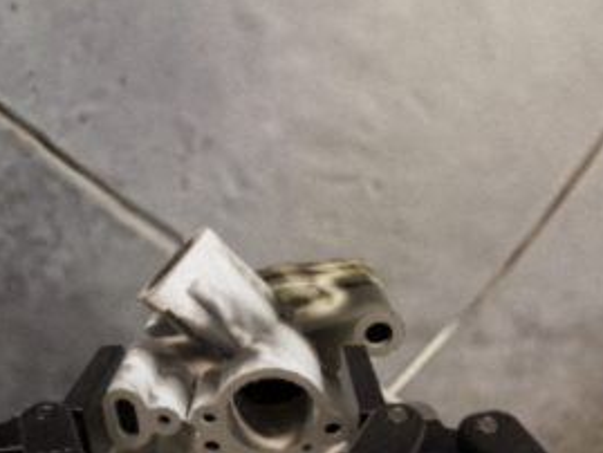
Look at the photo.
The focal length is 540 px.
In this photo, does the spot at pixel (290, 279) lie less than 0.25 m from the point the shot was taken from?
Yes.
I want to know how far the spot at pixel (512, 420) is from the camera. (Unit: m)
Around 0.104 m.
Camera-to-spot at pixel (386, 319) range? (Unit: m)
Around 0.154 m.
